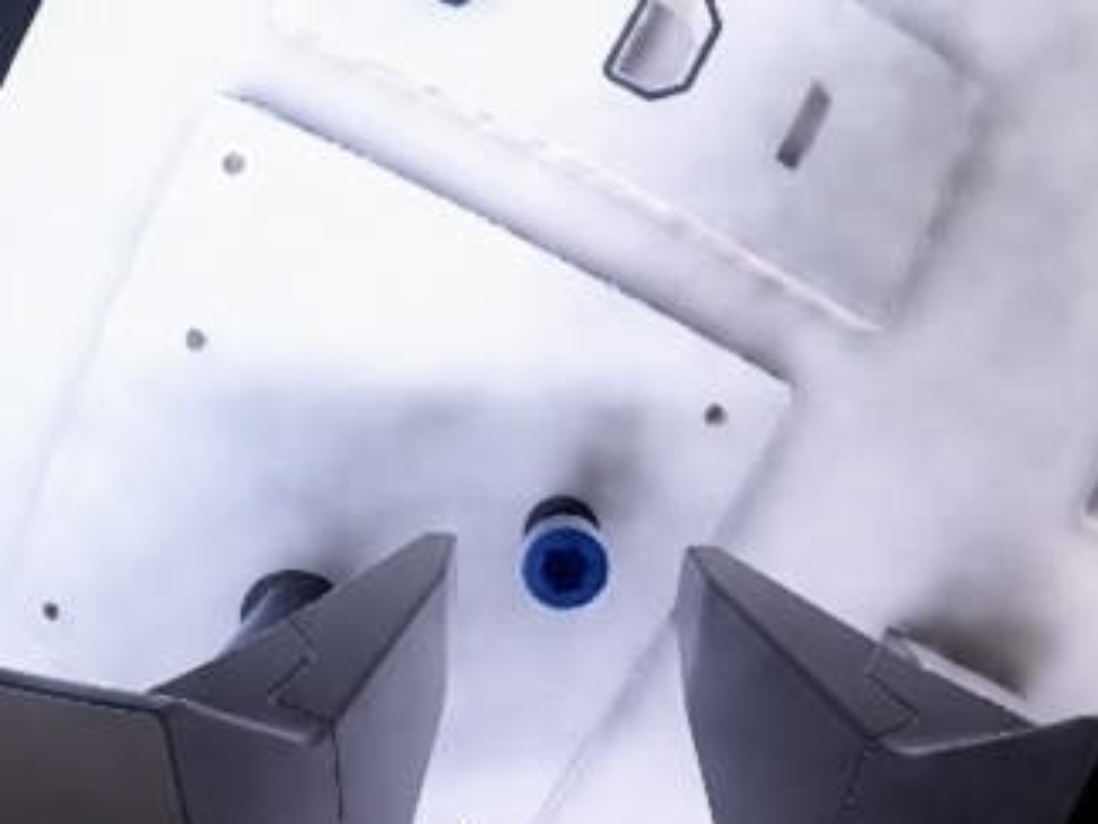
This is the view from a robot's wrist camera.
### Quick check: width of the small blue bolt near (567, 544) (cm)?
1.4 cm

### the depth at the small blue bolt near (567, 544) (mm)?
122 mm

